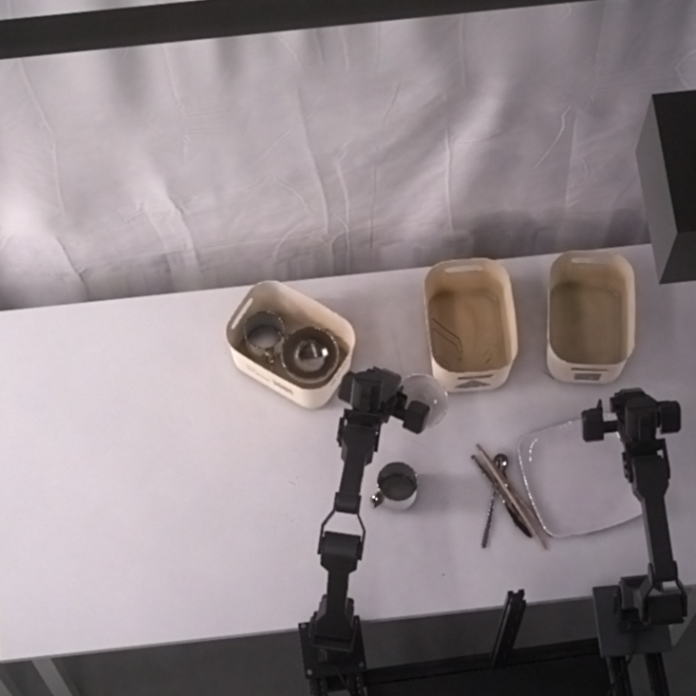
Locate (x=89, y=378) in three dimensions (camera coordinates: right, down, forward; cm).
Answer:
(-54.0, 6.4, 447.0)

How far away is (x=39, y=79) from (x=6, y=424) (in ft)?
3.069

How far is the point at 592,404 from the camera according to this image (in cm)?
444.9

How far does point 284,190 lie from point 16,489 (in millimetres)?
826

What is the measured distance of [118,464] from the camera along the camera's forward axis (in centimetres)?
440.2

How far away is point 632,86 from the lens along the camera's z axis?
13.304 feet

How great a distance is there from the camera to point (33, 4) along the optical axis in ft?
11.593

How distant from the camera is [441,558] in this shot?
4.331 meters

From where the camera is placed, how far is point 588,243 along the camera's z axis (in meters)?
4.713

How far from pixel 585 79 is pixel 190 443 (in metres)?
1.125

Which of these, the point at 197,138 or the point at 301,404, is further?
the point at 301,404

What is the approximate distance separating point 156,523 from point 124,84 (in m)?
0.994

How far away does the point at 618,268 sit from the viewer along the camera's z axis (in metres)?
4.451

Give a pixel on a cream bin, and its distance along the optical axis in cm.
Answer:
(465, 331), 450.3 cm

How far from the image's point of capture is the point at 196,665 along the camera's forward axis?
501.3 cm

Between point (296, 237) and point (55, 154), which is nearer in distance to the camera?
point (55, 154)

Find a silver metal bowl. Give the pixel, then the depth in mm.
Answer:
[311,345], 4472 mm

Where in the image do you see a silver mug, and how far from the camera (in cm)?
(270, 327), 450.3 cm

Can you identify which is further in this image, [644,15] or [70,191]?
[70,191]

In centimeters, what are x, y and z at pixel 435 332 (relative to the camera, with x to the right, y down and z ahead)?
(18.4, -3.2, 450.3)
